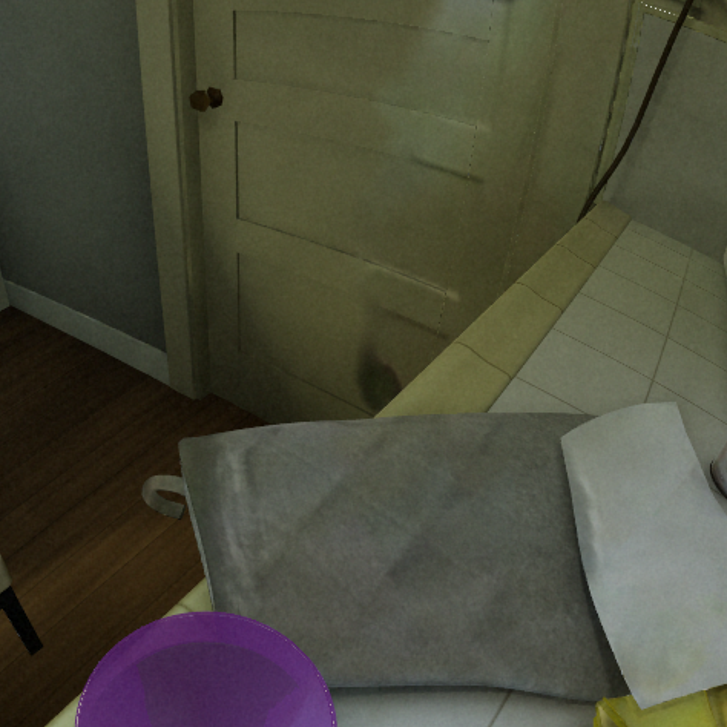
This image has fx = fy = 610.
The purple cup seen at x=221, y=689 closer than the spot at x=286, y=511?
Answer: yes
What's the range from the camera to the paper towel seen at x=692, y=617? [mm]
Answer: 260 millimeters
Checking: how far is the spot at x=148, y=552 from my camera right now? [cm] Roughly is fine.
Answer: 134 centimeters
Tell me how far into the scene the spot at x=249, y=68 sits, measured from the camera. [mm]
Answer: 1260 millimeters
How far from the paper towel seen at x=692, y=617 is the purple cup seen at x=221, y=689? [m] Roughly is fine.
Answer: 0.23 meters
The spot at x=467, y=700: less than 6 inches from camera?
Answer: no
